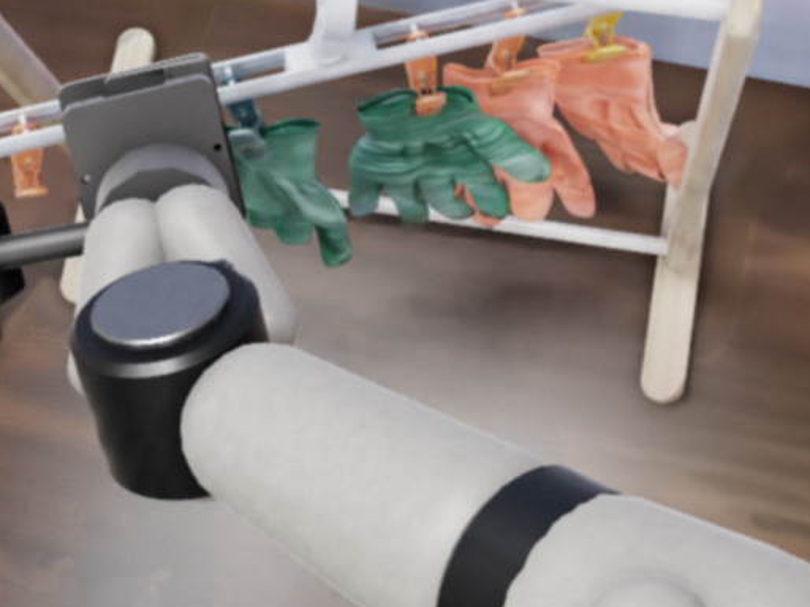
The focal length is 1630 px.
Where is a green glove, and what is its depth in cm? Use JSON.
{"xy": [377, 162], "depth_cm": 97.8}
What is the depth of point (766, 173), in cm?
117.2
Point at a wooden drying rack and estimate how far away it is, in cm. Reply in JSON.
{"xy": [711, 133], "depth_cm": 84.6}
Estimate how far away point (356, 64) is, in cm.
84.4
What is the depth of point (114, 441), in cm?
52.8
